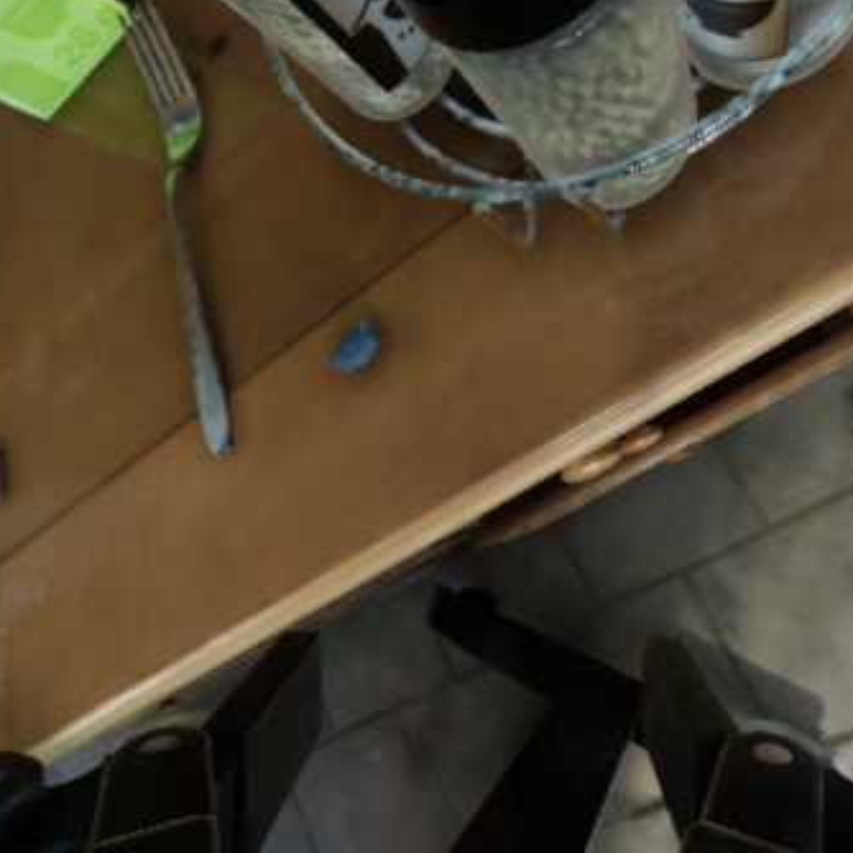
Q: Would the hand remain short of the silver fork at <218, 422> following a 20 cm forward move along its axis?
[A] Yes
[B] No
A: B
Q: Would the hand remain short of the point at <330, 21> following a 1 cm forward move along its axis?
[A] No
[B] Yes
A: B
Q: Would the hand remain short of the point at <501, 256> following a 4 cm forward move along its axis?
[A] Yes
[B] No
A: A
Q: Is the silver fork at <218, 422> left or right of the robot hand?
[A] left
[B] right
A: A
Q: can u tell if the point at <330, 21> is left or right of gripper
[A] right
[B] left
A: B
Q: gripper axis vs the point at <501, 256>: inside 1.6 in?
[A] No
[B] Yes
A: A
